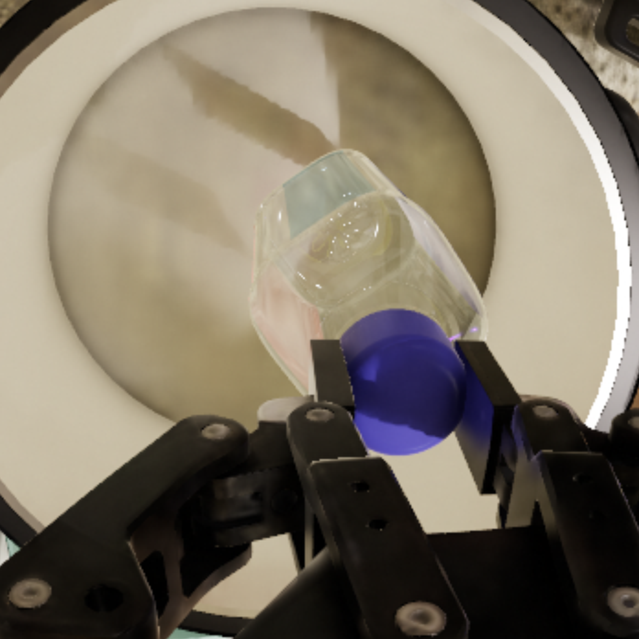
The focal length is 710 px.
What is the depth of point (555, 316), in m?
0.28
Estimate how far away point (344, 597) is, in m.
0.09
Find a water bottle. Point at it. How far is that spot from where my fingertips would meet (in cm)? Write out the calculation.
Where the fingertips would meet: at (394, 376), depth ≈ 17.4 cm
Water bottle: at (331, 234), depth ≈ 19.3 cm
Forward = object depth − fingertip depth = 19.3 − 17.4 = 1.9 cm
Right of the fingertips ≈ -1.5 cm
Down from the fingertips ≈ -3.7 cm
Distance = √(forward² + right² + down²) = √(1.9² + (-1.5)² + (-3.7)²) = 4.4 cm
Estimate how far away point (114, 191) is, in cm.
32.3
